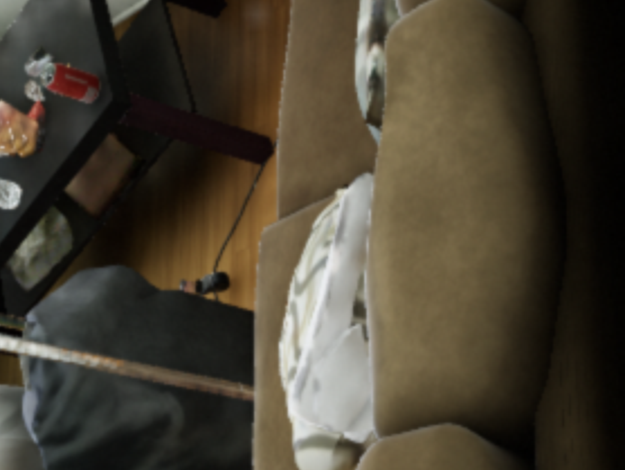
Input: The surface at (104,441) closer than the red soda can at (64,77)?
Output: yes
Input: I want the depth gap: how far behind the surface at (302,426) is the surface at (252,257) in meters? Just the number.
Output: 1.47
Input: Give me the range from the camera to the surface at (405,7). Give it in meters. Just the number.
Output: 2.12
